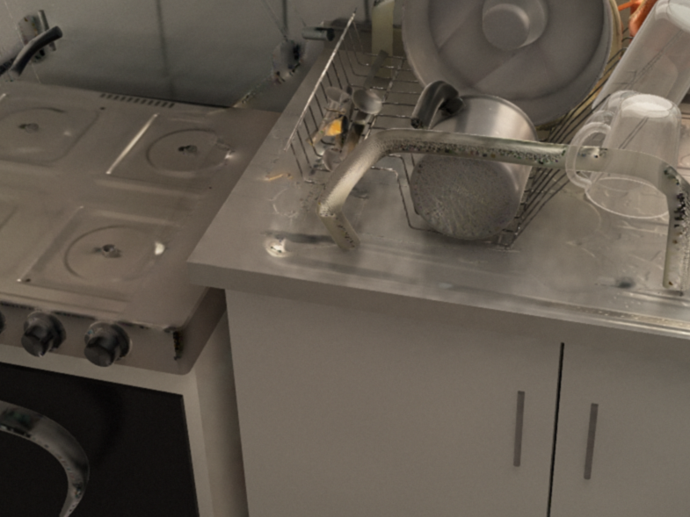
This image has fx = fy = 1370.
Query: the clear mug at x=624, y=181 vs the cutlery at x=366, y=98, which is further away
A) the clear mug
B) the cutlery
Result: B
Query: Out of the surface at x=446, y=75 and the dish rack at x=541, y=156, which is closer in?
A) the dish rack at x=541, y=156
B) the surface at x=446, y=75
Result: A
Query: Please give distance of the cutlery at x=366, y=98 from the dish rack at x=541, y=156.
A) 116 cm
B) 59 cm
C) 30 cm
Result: C
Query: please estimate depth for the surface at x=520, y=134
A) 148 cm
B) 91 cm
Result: A
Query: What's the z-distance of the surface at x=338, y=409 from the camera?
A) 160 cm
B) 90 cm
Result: A
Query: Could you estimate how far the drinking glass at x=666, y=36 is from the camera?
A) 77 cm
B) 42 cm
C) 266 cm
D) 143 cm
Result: D
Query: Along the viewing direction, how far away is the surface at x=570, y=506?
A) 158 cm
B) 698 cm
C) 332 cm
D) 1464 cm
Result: A
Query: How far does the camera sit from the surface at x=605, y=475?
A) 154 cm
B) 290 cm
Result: A
